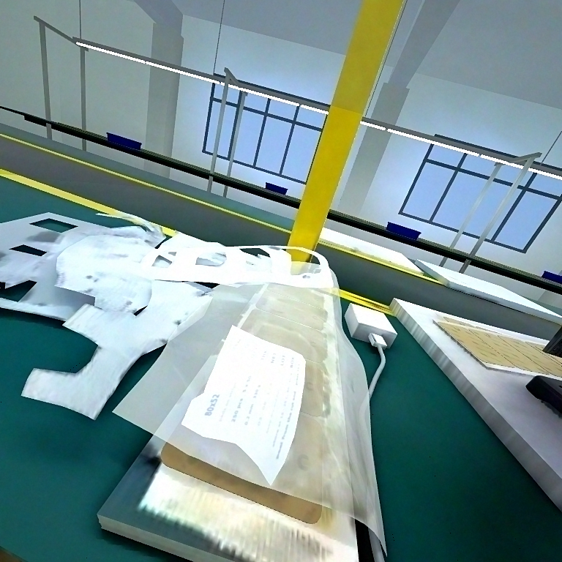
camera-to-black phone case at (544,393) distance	23.3 centimeters
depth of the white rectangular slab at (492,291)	77.9 centimeters
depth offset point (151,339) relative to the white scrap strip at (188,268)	-8.7 centimeters
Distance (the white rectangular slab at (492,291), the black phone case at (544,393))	70.4 centimeters
